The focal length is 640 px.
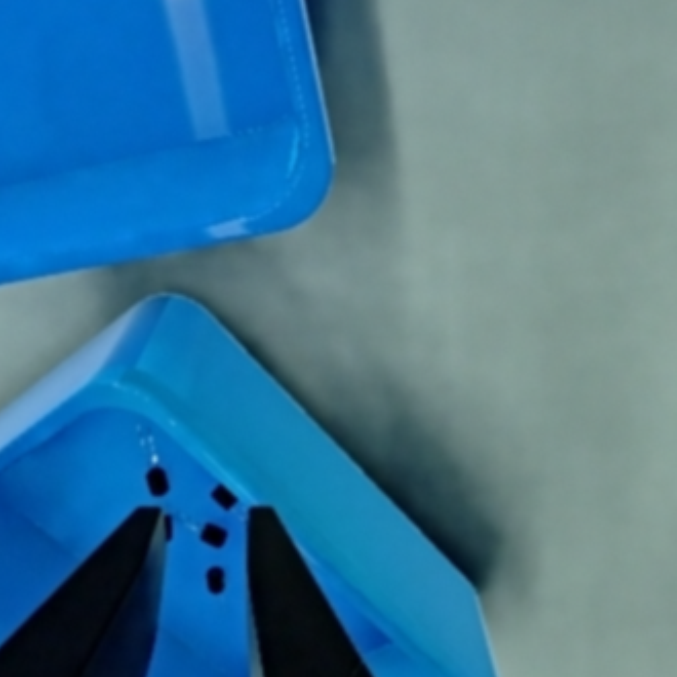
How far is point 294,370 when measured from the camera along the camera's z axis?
7.50 inches

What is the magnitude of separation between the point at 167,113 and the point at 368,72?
4.9 centimetres

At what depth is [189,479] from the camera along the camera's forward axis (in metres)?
0.21

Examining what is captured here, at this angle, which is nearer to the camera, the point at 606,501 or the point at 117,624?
the point at 117,624

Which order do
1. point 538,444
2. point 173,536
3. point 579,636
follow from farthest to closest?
point 579,636 → point 173,536 → point 538,444

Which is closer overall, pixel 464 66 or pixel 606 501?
pixel 464 66

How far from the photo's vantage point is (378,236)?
0.553 ft

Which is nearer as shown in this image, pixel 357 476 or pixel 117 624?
pixel 117 624

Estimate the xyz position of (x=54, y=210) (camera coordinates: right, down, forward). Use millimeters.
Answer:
(-62, -28, 133)

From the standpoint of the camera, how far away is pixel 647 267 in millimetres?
173

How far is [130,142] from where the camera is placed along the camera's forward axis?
0.15m

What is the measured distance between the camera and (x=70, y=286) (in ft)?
0.58

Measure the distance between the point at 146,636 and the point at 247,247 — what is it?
105 mm

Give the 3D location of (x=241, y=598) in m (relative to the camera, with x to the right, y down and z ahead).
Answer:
(-0.037, 0.096, 0.240)

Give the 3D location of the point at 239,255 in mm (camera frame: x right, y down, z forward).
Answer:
(-27, -23, 171)

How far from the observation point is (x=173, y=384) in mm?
142

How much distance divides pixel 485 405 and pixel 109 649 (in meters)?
0.14

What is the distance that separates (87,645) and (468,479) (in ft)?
0.52

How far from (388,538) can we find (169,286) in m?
0.10

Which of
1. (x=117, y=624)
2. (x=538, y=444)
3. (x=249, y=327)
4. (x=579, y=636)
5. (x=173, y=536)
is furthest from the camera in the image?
(x=579, y=636)

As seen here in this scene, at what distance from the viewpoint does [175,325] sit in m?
0.16

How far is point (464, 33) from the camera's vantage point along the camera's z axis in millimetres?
144
